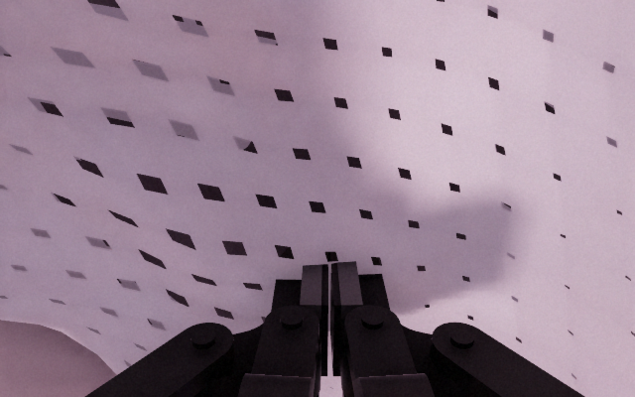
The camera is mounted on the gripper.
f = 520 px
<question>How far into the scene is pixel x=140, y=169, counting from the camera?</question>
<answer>12.1 centimetres</answer>
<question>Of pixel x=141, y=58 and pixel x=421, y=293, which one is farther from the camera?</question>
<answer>pixel x=421, y=293</answer>
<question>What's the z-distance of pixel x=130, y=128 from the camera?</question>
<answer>11.7 centimetres</answer>
